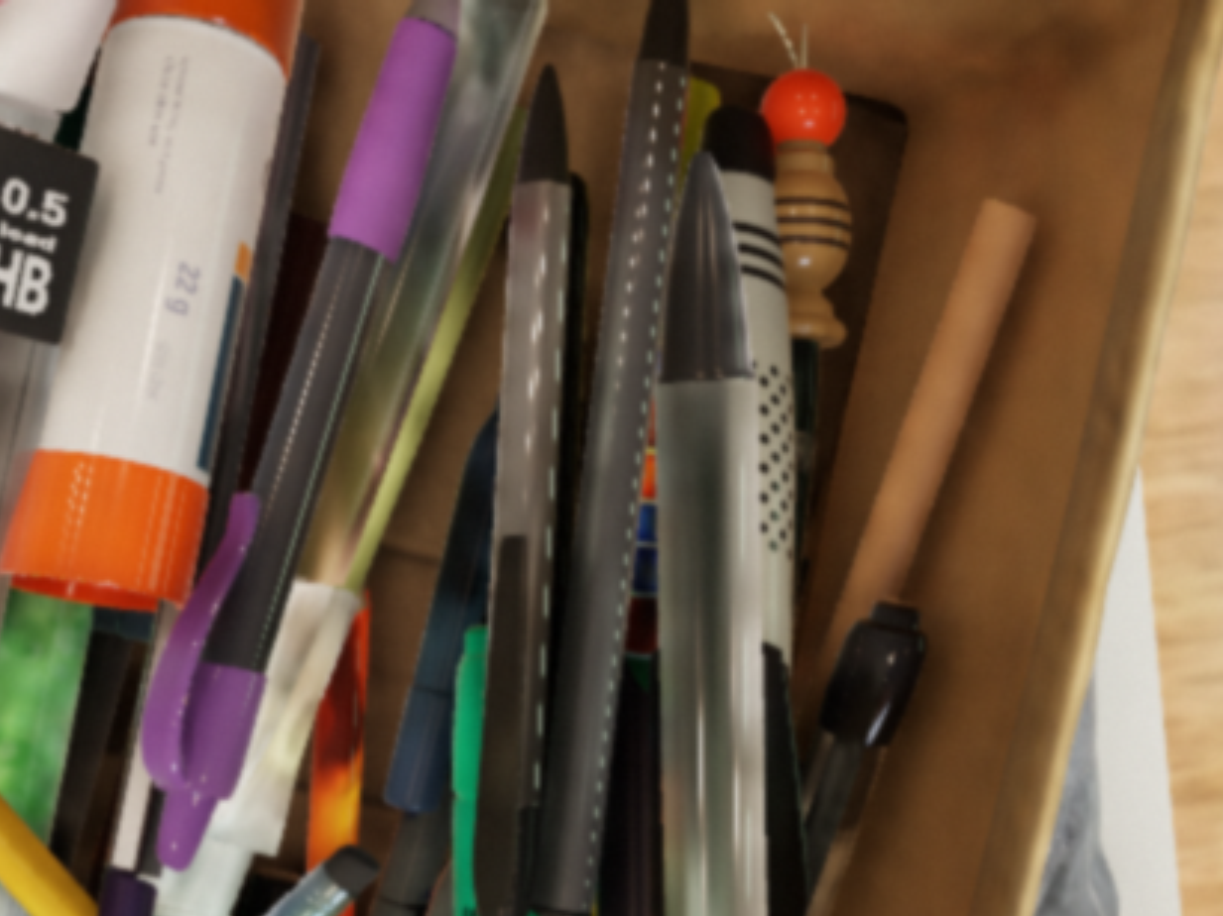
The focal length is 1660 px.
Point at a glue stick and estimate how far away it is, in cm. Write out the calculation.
Pixel: (144, 304)
Edge pixels: (89, 603), (204, 21)
Size in pixels = sqrt((204 - 89)^2 + (603 - 21)^2) = 593 px
Physical size: about 8.2 cm
Distance from the camera = focal length * physical size / size in pixels = 1660 * 8.2 / 593 = 23.0 cm
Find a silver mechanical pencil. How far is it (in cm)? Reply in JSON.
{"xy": [703, 596], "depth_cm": 13.8}
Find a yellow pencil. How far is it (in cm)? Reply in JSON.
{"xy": [31, 875], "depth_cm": 21.2}
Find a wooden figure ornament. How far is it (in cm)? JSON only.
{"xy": [810, 224], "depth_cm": 24.8}
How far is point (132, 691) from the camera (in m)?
0.26
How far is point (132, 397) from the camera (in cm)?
21.6
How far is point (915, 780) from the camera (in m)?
0.22
